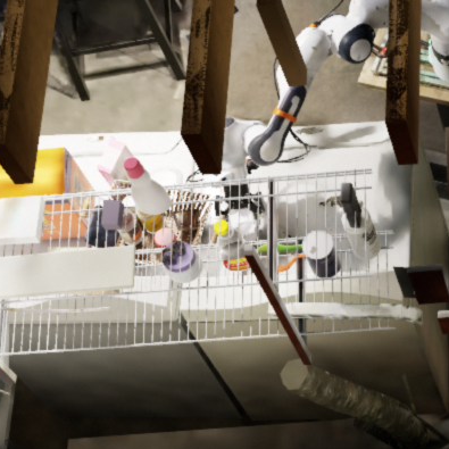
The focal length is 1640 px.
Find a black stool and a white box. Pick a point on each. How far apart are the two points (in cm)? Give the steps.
Black stool: pixel (157, 34), depth ≈ 614.6 cm
White box: pixel (14, 227), depth ≈ 428.9 cm
Difference across the image ≈ 74.8 cm
Depth difference = 614.6 − 428.9 = 185.7 cm
Total distance = √(difference across the image² + depth difference²) = √(74.8² + 185.7²) = 200.2 cm
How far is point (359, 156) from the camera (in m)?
5.027
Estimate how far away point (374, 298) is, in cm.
469.1
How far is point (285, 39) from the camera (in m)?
3.428
